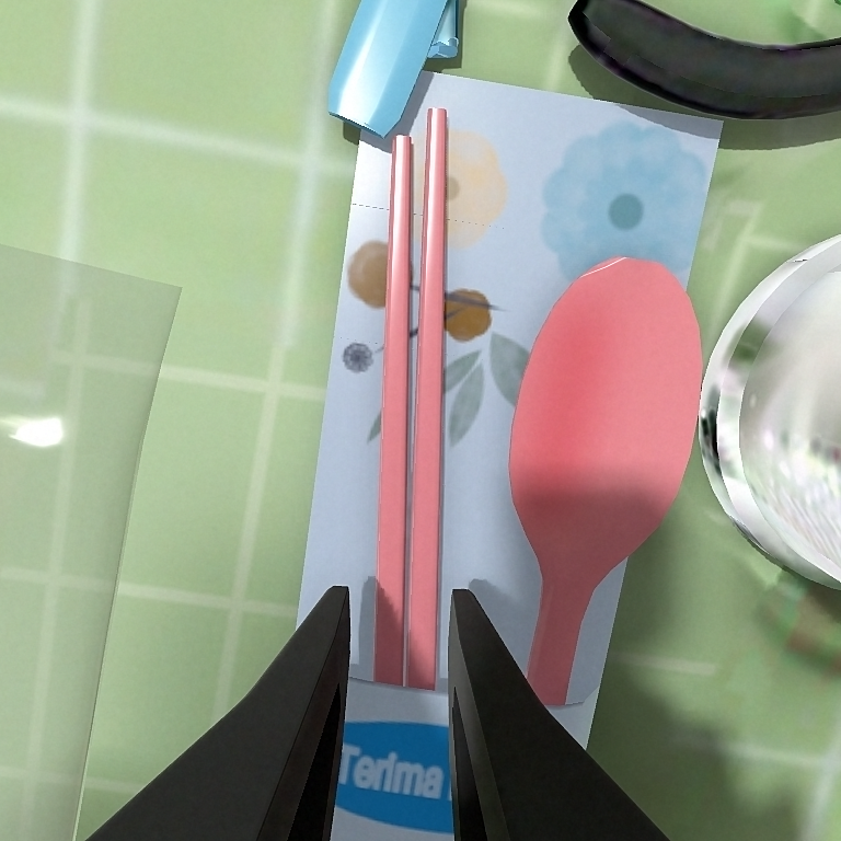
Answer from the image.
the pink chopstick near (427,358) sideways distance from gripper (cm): right 0.5
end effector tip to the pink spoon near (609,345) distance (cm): 6.0
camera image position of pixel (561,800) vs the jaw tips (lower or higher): lower
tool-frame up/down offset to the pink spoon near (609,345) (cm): up 3.7
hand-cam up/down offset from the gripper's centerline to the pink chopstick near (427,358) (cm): up 3.5
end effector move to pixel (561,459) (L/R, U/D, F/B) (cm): right 2.9, up 1.7, forward 2.1
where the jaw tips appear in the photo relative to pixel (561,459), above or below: below
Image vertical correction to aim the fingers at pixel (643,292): up
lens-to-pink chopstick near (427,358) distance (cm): 11.6
